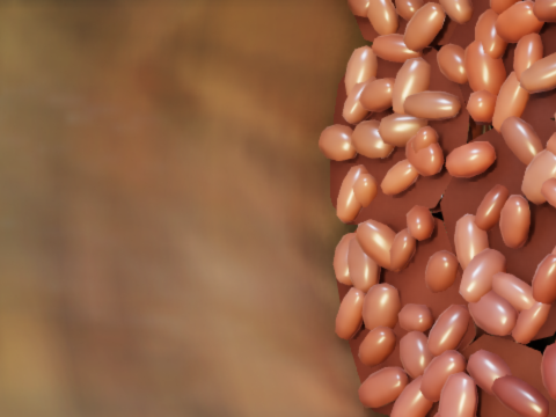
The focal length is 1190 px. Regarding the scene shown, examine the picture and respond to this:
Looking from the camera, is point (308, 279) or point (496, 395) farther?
point (308, 279)

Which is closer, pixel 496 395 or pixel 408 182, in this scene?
pixel 496 395

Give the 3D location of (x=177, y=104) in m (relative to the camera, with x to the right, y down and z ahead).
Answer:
(-0.020, -0.020, 0.234)

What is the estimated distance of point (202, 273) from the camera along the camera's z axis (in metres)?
0.229

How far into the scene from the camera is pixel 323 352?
23.9 centimetres

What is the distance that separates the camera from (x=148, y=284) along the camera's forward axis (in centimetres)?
22.0

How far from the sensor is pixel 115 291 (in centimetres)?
21.5

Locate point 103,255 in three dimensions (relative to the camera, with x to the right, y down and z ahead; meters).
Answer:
(-0.032, 0.009, 0.216)

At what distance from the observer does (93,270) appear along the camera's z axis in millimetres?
214

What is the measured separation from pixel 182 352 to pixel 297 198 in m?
0.049

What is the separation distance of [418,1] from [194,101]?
50 millimetres

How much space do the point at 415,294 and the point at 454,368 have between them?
2.1 centimetres

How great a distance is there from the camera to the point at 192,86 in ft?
0.776

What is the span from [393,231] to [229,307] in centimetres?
3.6

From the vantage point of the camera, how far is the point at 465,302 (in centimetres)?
22.2

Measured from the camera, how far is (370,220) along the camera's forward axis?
0.772 feet

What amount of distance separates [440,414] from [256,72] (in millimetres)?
80

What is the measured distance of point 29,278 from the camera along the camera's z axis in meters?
0.205

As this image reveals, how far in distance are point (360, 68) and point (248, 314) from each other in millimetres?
58

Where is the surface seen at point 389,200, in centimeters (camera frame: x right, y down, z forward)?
(2.3, -0.2, 24.2)

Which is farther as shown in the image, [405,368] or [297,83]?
[297,83]
